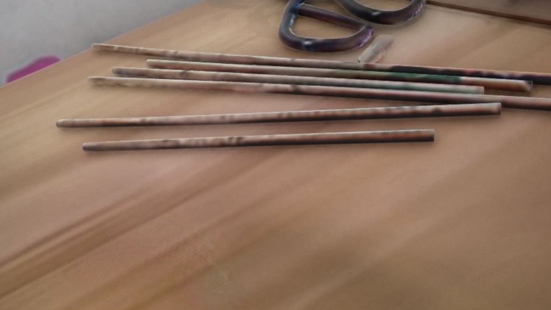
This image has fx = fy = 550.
**Question:** The black scissors at (417, 3) are how far from the camera? Roughly is fine.
**Answer:** 0.31 m.

**Question:** Camera-to-small flat whitish scrap at (378, 43) range? Roughly is fine.
**Answer:** 0.30 m.

**Question:** What's the distance to the spot at pixel (336, 50) from the camera position? Roughly is fine.
**Answer:** 0.31 m.

**Question:** Compare the depth of the spot at pixel (541, 3) and the long thin stick at (516, 100); which is closer to the camera?
**Answer:** The long thin stick at (516, 100).

**Question:** Given the spot at pixel (312, 70) and the spot at pixel (196, 54), return the one farther from the camera.
**Answer:** The spot at pixel (196, 54).

